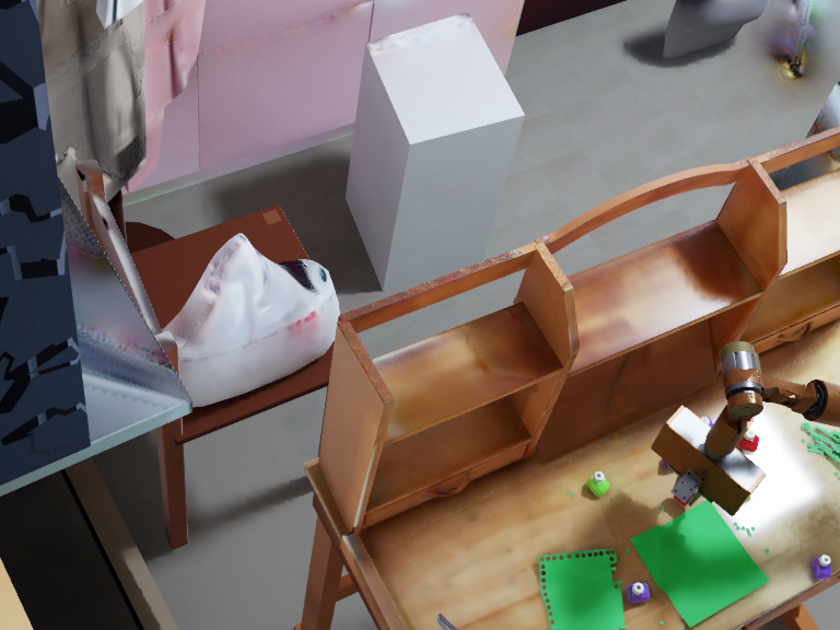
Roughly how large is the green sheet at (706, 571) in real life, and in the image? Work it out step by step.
Real size ≈ 15.2 cm
Edges: (674, 518), (727, 605)
Size in the image = sqrt((727 - 674)^2 + (605 - 518)^2) = 102 px
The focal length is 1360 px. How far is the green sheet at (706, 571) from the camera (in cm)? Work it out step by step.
Depth = focal length * real size / size in the image = 1360 * 15.2 / 102 = 202.7 cm
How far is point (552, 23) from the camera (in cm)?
364.5
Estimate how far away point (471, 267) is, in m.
1.759
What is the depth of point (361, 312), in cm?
169.4
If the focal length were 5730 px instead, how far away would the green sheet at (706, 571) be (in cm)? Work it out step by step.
Depth = focal length * real size / size in the image = 5730 * 15.2 / 102 = 853.9 cm
